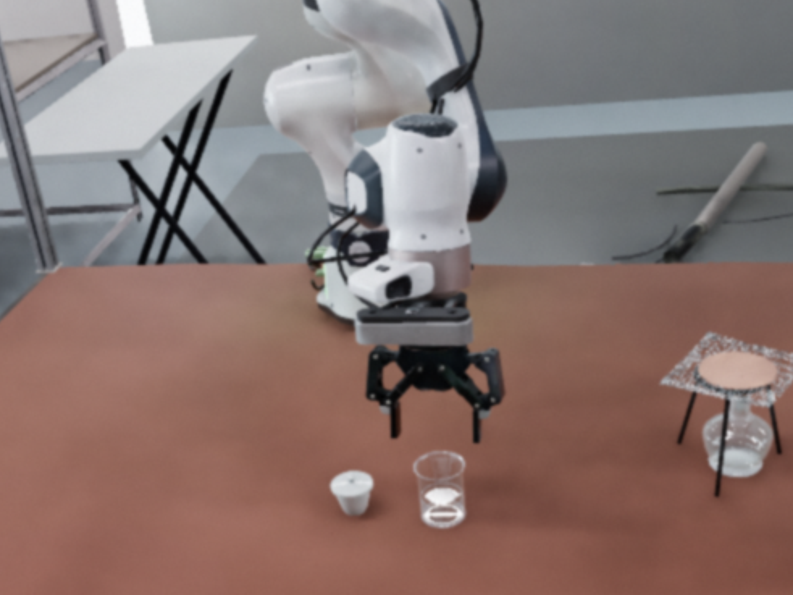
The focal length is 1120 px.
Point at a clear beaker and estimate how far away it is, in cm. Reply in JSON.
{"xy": [440, 469], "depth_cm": 131.7}
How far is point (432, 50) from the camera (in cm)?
124.9
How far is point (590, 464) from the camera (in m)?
1.363
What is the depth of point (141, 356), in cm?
179.0
